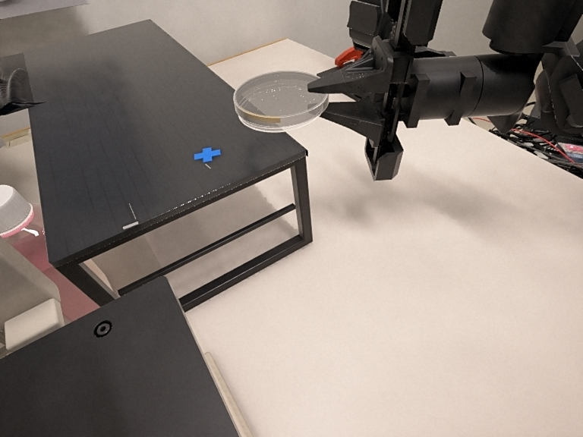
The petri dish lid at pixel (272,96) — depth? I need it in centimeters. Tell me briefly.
The petri dish lid at pixel (272,96) lies at roughly 31.1cm from the camera.
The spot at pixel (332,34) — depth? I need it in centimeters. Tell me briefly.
The spot at pixel (332,34) lies at roughly 106.1cm from the camera.
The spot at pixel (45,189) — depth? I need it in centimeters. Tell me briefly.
The spot at pixel (45,189) lies at roughly 30.9cm from the camera.
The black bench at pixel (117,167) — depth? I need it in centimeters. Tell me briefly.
The black bench at pixel (117,167) lies at roughly 32.5cm from the camera.
